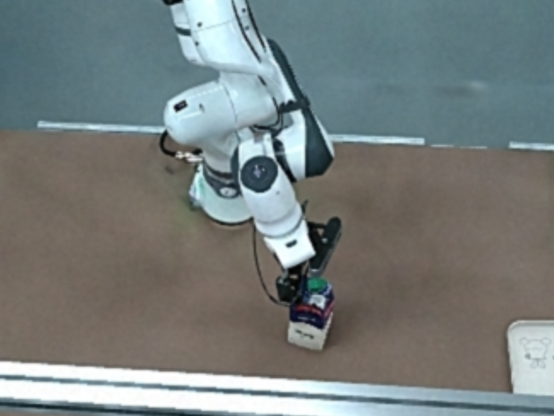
Relative to the camera, is pixel (519, 413) nearer than pixel (370, 184)? Write 1 for yes and 0 for no.
1

What is the depth value of pixel (60, 178)? Round it.
279 centimeters.

What is the direct line distance between pixel (444, 353) and pixel (60, 178)? Round it.
95 centimeters.

Quick one: depth of pixel (500, 372)? Round it.
252 centimeters.

